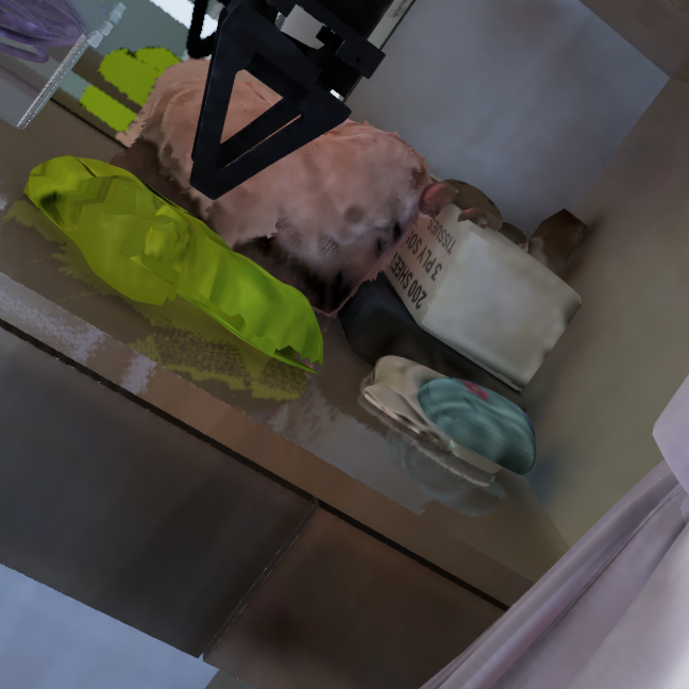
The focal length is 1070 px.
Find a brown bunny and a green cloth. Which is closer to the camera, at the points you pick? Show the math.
Brown bunny: at (460, 195), depth ≈ 77.3 cm
Green cloth: at (267, 312), depth ≈ 55.6 cm
Comparison: 55.6 < 77.3
Answer: green cloth
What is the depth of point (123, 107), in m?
0.81
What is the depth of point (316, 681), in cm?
55.1
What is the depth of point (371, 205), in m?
0.74
